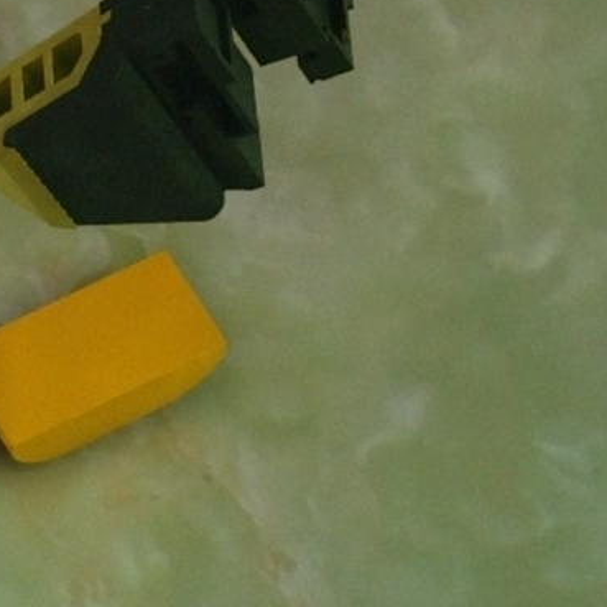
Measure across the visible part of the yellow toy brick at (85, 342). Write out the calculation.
Real size ≈ 3.6 cm
Opposite edges: (64, 297), (124, 424)
Size in the image = √((124 - 64)² + (424 - 297)²) = 140 px
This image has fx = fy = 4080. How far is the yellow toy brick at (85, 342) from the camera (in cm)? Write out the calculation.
Depth = focal length · real size / size in the image = 4080 · 3.6 / 140 = 104.9 cm
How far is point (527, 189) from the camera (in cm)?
110.6
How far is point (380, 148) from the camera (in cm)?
111.1
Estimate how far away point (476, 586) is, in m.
1.04
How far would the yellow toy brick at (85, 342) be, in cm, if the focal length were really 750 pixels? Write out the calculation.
Depth = focal length · real size / size in the image = 750 · 3.6 / 140 = 19.3 cm
